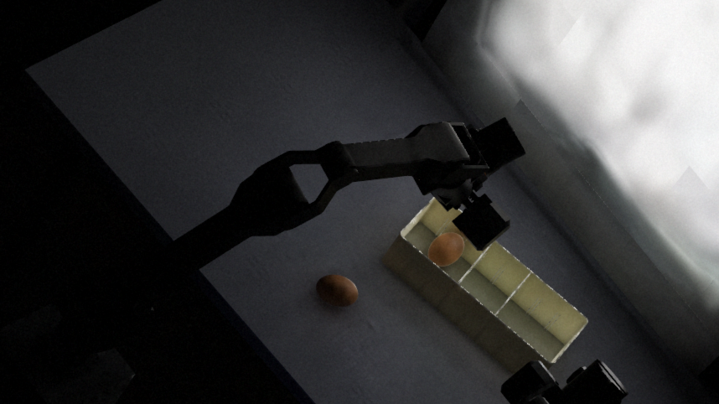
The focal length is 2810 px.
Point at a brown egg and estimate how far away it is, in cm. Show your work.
Position in the image: (336, 284)
Edges: (316, 291), (357, 291)
Apparent size = 357 - 316 = 41 px
Physical size ≈ 5.7 cm
Depth = focal length × physical size / apparent size = 2810 × 5.7 / 41 = 390.7 cm
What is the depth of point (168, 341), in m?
4.718
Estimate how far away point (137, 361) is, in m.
4.665
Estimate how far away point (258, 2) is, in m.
4.169
